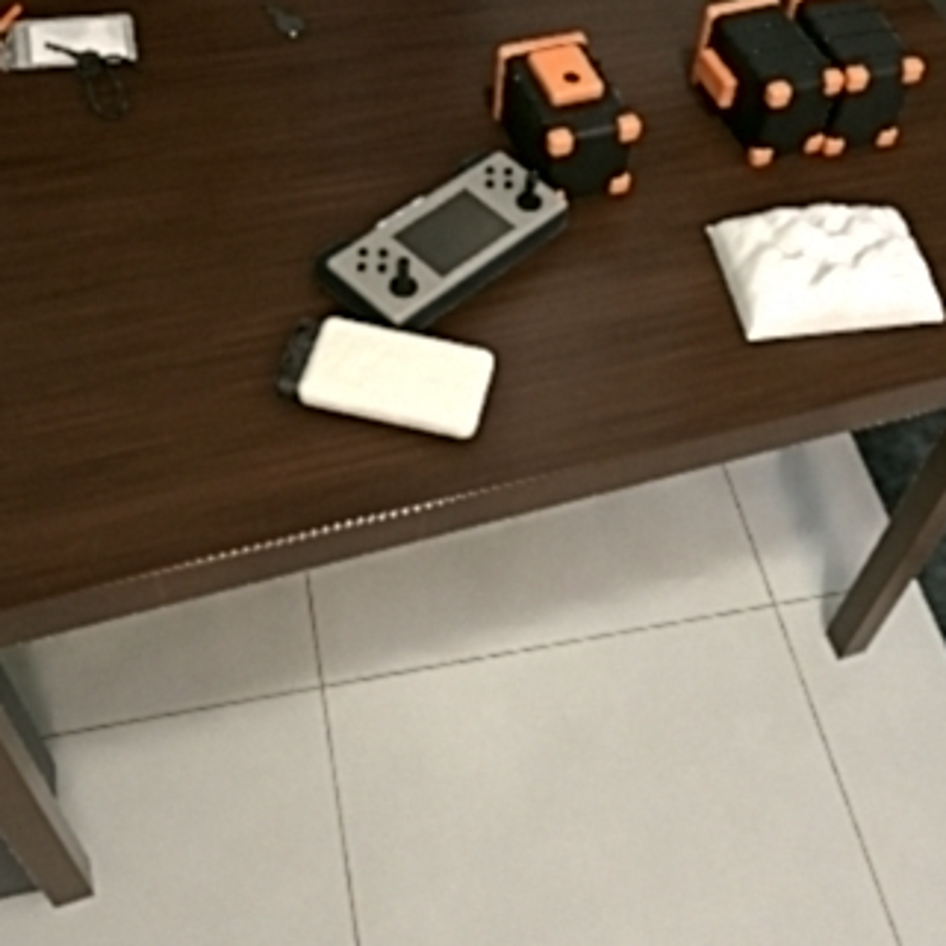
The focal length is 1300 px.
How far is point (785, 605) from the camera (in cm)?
175.2
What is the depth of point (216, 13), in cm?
122.8
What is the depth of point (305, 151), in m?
1.129
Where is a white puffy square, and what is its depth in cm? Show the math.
Location: (844, 260)
Endpoints: (728, 278), (919, 259)
Apparent size = sqrt((919 - 728)**2 + (278 - 259)**2) = 192 px
Real size ~ 16.3 cm
Distance = focal length * real size / apparent size = 1300 * 16.3 / 192 = 110.4 cm
